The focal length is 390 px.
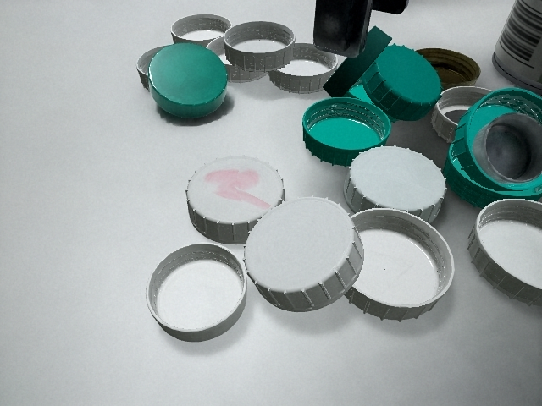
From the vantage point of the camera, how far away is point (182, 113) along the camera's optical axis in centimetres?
19.9

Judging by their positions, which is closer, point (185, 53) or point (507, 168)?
point (507, 168)

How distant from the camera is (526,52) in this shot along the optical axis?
21.2cm

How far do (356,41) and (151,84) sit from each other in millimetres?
102

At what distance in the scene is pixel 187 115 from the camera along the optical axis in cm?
20.0

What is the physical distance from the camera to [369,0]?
0.149 meters

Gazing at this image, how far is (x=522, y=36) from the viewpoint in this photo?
8.34 inches

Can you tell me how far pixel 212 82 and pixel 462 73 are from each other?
0.483ft

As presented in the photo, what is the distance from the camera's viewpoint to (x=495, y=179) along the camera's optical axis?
15.3cm

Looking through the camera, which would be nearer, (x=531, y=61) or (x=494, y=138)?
(x=494, y=138)

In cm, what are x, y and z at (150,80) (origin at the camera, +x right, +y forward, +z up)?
(-6.1, 19.4, 6.2)

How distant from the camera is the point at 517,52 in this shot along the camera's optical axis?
21.7 centimetres

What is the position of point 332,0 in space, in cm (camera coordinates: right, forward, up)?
(2.3, 14.7, 7.8)

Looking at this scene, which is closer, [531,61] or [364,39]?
[364,39]

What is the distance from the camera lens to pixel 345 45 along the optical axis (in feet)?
0.515

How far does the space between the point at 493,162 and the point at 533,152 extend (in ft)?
0.054

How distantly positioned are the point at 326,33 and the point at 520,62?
5.23 inches
